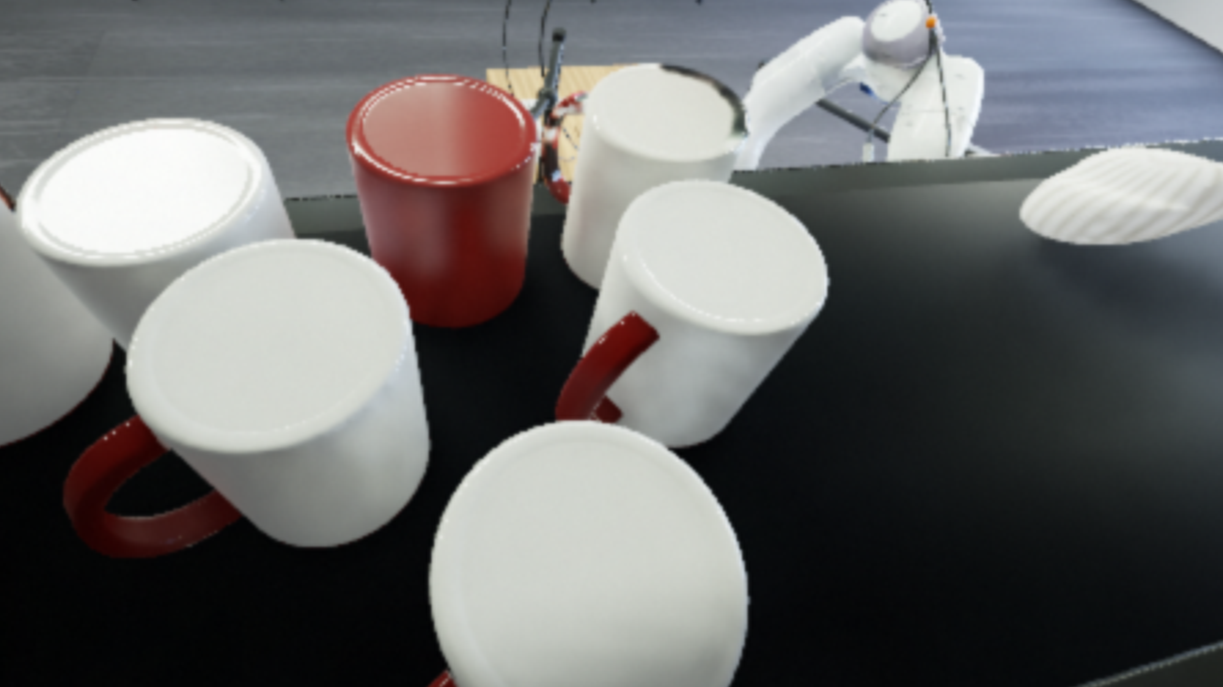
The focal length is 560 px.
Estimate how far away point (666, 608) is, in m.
0.14
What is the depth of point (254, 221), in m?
0.20
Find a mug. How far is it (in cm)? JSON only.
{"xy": [625, 575], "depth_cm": 14.3}
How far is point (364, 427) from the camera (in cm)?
16.7
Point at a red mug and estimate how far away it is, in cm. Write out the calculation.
Position in the image: (446, 256)
Edges: (442, 74), (442, 326)
Size in the image = 326 - 74 = 252 px
True size ≈ 12.0 cm
Depth = focal length × true size / size in the image = 560 × 12.0 / 252 = 26.7 cm
